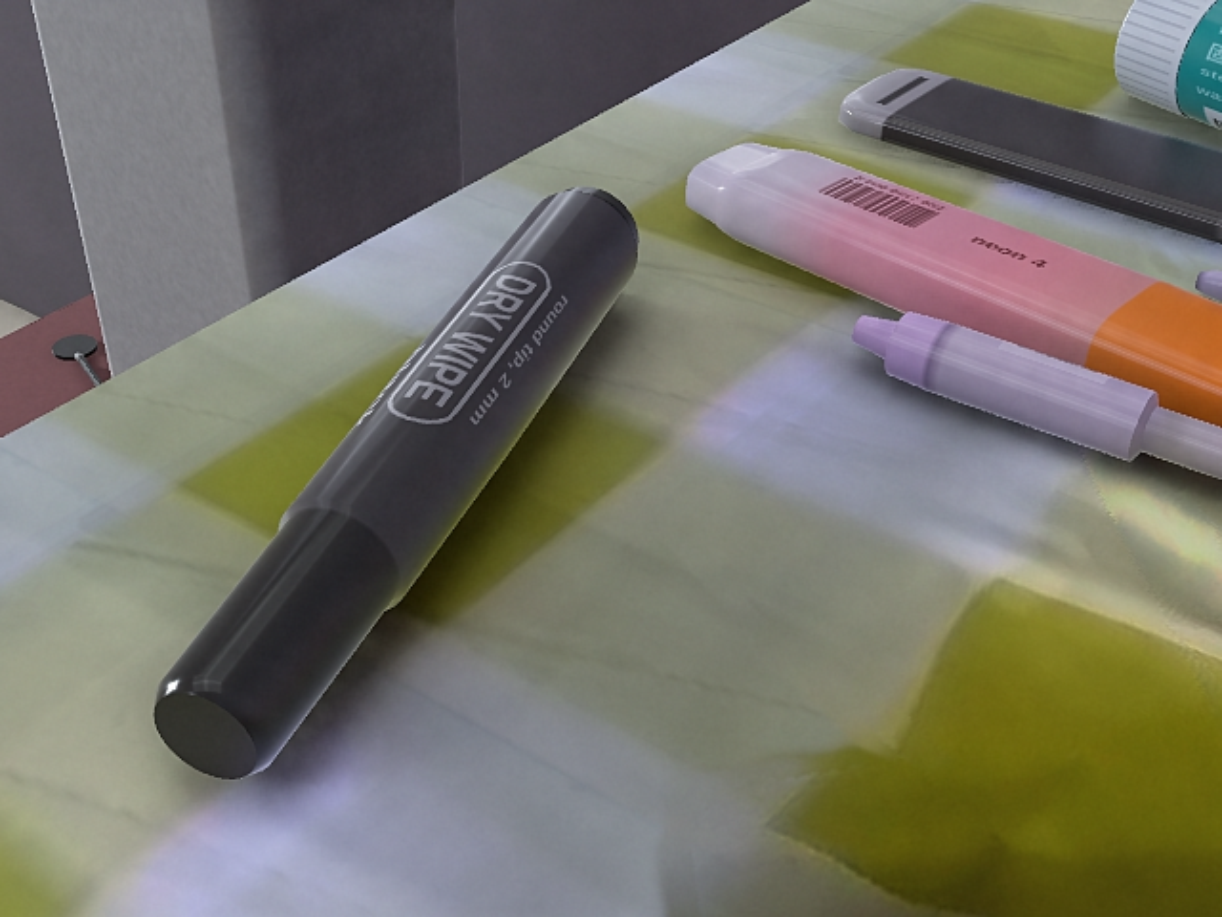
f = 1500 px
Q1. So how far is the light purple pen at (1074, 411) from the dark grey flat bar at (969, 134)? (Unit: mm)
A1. Approximately 106 mm.

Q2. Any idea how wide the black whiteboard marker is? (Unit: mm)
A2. Approximately 19 mm.

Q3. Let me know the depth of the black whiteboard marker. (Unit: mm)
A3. Approximately 178 mm.

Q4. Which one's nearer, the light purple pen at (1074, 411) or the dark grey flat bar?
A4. The light purple pen.

